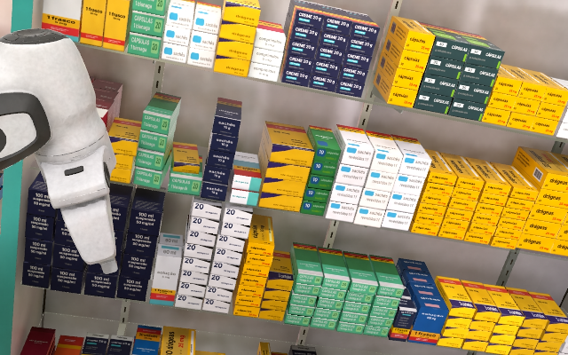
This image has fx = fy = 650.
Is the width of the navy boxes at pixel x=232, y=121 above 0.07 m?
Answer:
No
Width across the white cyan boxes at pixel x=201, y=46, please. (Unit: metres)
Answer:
About 0.04 m, judging by the image.
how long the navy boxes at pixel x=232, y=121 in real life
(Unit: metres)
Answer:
Roughly 0.20 m at its longest.
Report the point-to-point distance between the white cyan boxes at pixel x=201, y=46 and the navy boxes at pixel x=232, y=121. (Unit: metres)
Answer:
Around 0.15 m, point to point.
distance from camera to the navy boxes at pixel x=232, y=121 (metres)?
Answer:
I'd say 1.19 m.
